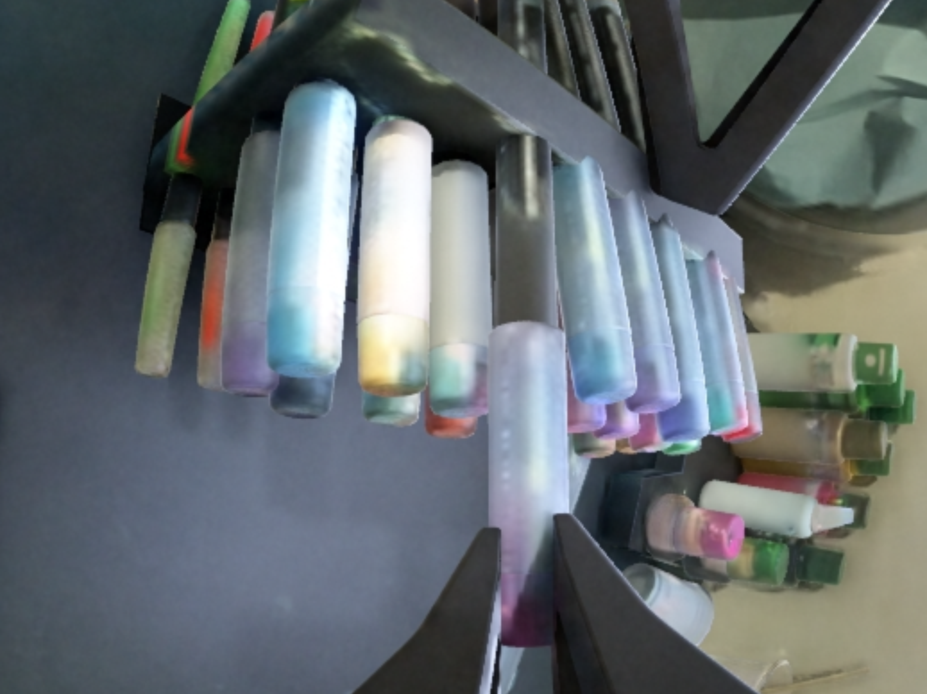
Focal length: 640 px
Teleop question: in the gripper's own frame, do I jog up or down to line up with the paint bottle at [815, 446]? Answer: down
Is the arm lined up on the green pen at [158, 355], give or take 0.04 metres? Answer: no
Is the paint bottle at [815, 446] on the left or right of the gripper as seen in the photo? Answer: right
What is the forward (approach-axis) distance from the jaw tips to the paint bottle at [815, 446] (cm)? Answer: 23.0 centimetres
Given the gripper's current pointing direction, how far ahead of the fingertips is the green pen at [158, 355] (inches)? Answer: 2.0 inches
